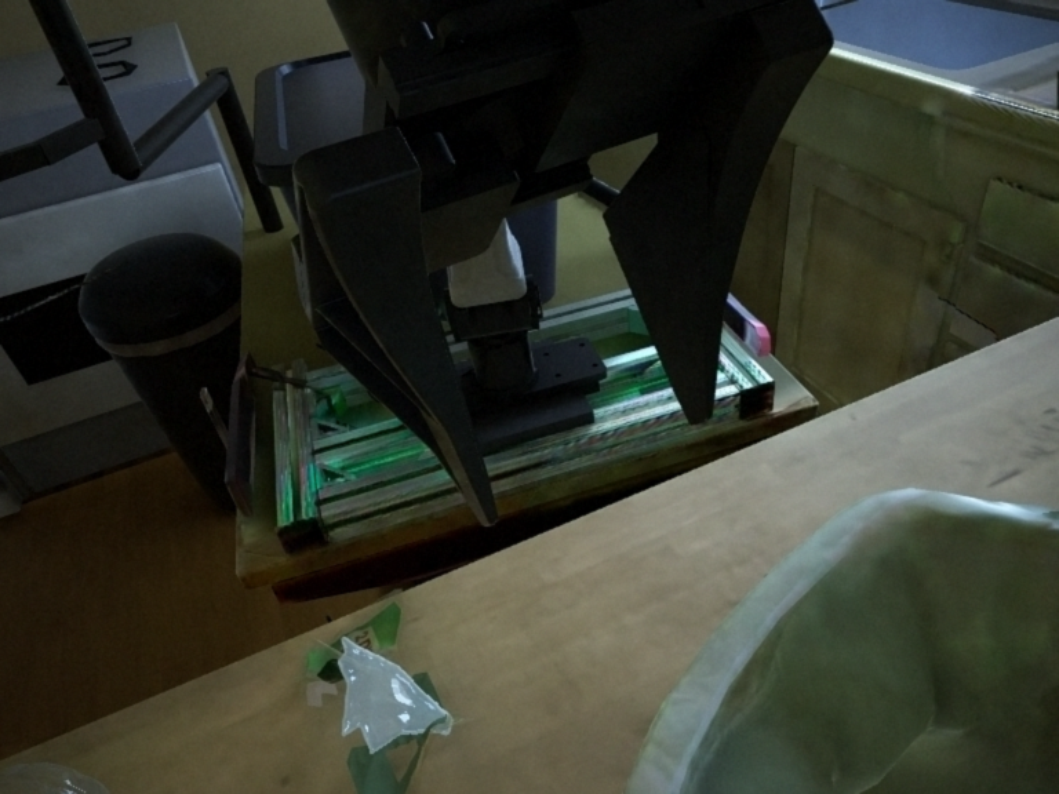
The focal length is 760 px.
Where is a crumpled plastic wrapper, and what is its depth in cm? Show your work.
Position in the image: (393, 669)
Edge pixels: (325, 736), (437, 672)
Apparent size = sqrt((437 - 325)^2 + (736 - 672)^2) = 129 px
True size ≈ 7.2 cm
Depth = focal length * true size / apparent size = 760 * 7.2 / 129 = 42.4 cm
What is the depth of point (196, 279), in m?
1.52
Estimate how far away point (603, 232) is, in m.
1.16
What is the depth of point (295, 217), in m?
0.86
